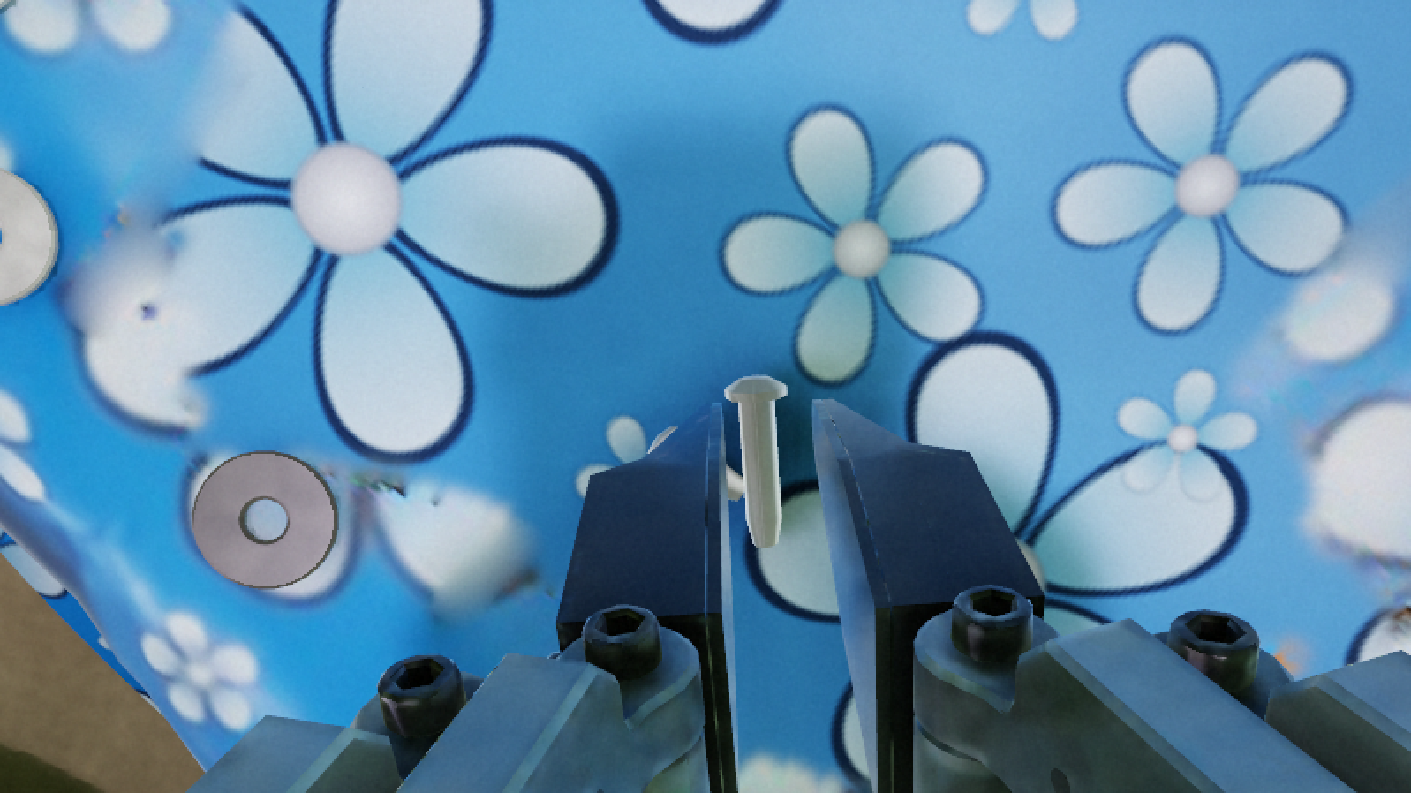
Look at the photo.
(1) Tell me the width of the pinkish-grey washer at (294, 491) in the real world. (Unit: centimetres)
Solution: about 1.9 centimetres
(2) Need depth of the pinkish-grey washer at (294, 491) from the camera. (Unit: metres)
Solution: about 0.145 metres
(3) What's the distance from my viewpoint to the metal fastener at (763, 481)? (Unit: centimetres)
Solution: about 14.6 centimetres
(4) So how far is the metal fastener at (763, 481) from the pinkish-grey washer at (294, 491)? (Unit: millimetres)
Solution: about 63 millimetres
